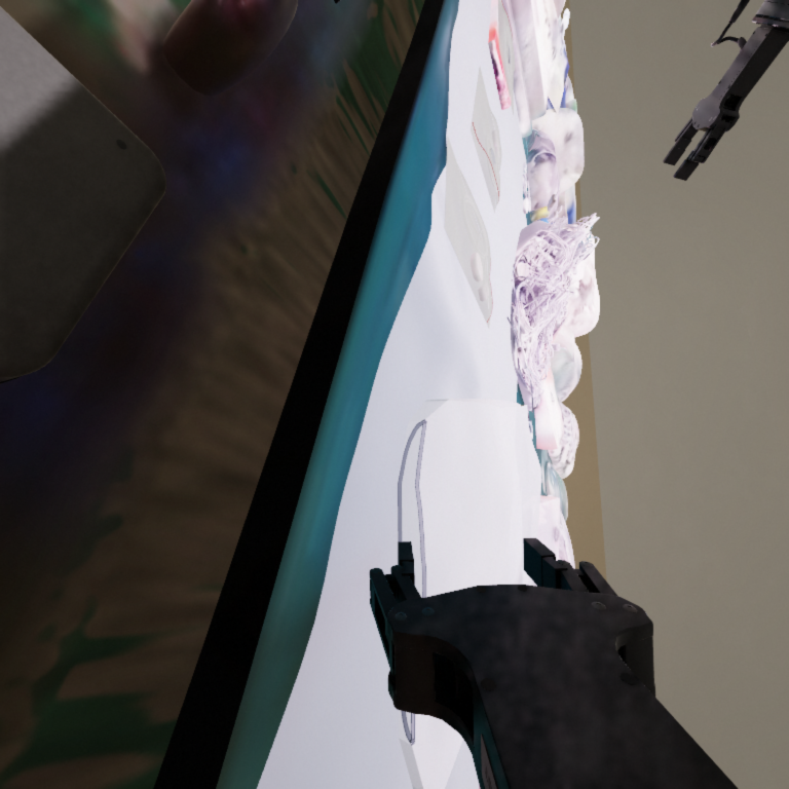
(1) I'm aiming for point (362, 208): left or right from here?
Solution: left
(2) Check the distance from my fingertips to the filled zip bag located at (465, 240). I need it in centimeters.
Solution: 26
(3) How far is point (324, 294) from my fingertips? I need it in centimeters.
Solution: 17
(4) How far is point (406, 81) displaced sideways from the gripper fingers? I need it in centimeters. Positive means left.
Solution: 3
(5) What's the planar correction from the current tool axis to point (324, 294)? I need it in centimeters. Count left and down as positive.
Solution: (8, -15)
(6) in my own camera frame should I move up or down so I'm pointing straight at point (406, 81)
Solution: up
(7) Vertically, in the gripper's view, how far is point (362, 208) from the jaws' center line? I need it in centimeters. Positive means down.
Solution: -21
